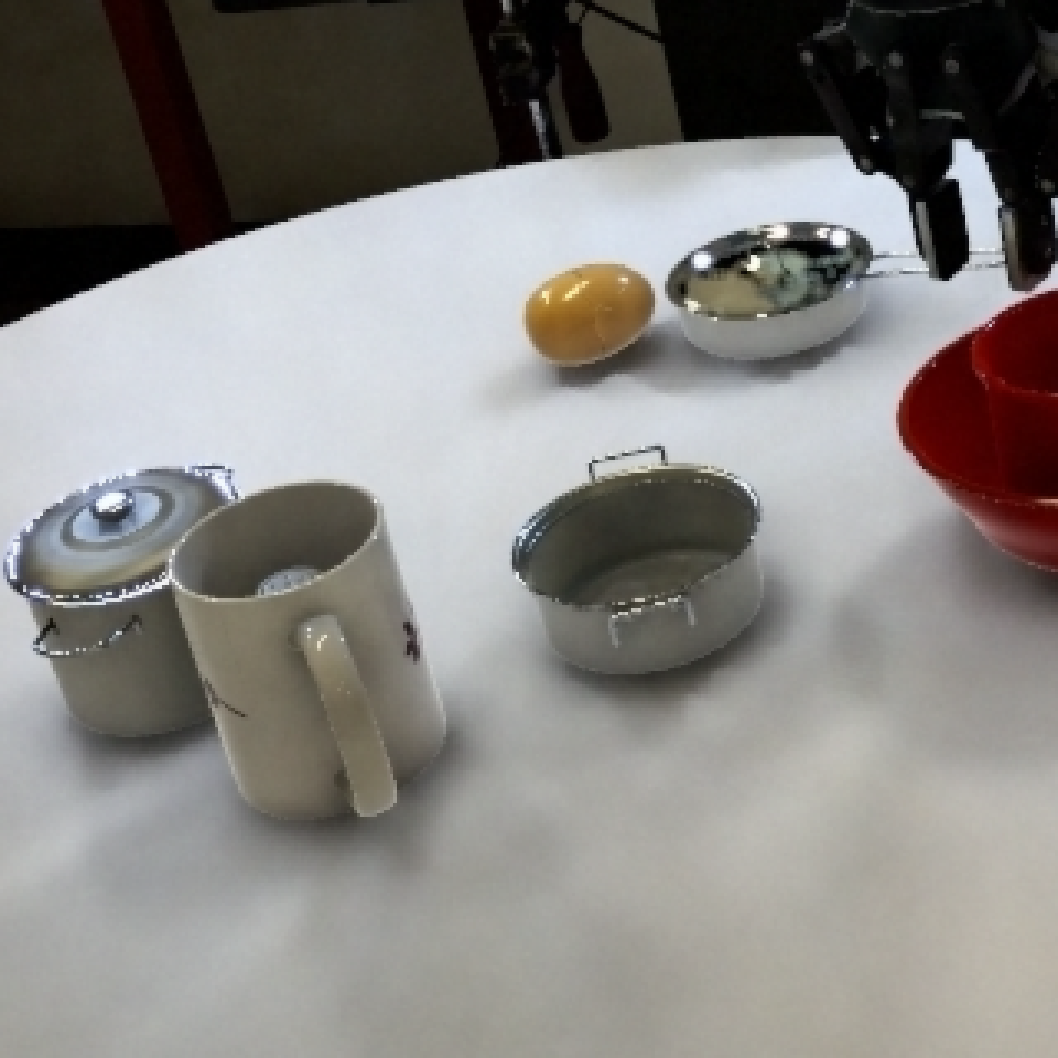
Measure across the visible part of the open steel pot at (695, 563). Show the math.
Real size ≈ 9.6 cm
Edge pixels: (513, 566), (756, 555)
Size in pixels = √((756 - 513)² + (566 - 555)²) = 243 px
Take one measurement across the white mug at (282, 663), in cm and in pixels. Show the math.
Real size ≈ 8.0 cm
Edge pixels: (205, 689), (416, 619)
Size in pixels = √((416 - 205)² + (689 - 619)²) = 222 px
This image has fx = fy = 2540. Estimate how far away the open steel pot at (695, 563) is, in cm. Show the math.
Depth = focal length · real size / size in pixels = 2540 · 9.6 / 243 = 100.3 cm
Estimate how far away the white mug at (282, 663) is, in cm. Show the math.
Depth = focal length · real size / size in pixels = 2540 · 8.0 / 222 = 91.5 cm
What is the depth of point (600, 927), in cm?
84.8
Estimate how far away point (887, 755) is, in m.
0.902
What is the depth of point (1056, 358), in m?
1.021
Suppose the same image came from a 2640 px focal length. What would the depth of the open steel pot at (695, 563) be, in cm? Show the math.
Depth = focal length · real size / size in pixels = 2640 · 9.6 / 243 = 104.3 cm
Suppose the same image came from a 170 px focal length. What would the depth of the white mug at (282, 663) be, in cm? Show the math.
Depth = focal length · real size / size in pixels = 170 · 8.0 / 222 = 6.1 cm
